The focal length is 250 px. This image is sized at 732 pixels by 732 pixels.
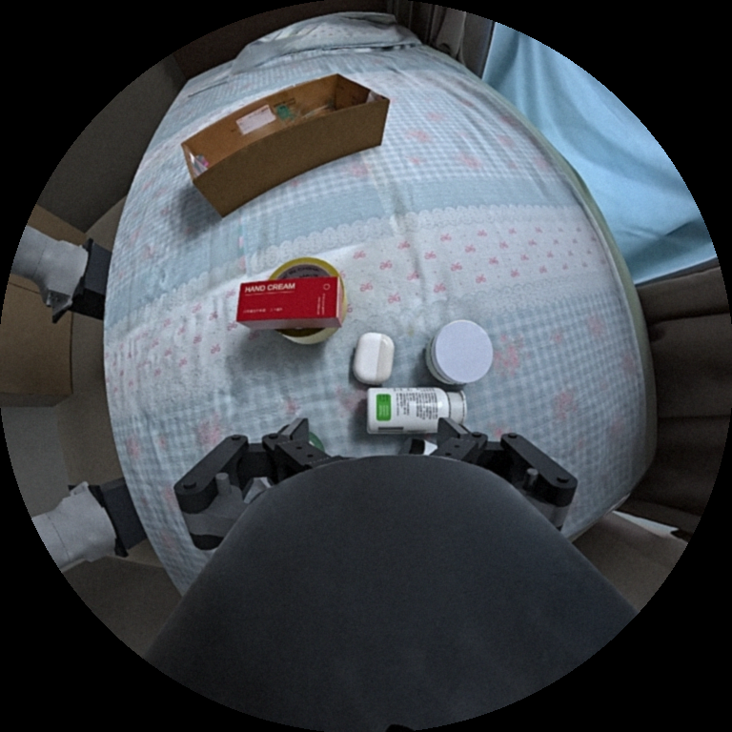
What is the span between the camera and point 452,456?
0.084 metres

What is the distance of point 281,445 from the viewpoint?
3.68 inches

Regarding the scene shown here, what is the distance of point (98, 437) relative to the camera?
0.789 meters

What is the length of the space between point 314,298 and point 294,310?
2.1 cm

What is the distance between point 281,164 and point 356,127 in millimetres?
129

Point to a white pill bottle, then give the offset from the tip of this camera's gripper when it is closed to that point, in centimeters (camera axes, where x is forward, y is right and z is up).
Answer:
(421, 416), offset (7.3, 4.9, -0.5)

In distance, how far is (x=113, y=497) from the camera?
0.980ft

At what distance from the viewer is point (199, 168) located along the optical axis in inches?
9.64

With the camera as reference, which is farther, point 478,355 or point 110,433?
point 110,433

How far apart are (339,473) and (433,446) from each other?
9.27 inches

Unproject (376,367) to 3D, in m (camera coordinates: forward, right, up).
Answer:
(0.271, 0.012, -0.002)

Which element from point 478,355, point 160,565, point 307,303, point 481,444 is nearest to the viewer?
point 481,444

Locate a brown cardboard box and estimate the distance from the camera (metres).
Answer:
(295, 119), 0.302 metres

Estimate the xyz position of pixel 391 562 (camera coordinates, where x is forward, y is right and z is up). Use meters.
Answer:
(0.017, 0.002, -0.017)

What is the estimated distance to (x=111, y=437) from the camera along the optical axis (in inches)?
31.12

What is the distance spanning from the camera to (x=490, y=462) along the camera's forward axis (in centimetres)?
10.8

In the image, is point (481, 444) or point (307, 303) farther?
point (307, 303)

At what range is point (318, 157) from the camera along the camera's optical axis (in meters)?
0.299

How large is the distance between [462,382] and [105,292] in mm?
814

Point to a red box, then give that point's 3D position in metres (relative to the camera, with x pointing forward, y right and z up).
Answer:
(294, 300), at (0.218, -0.065, 0.059)
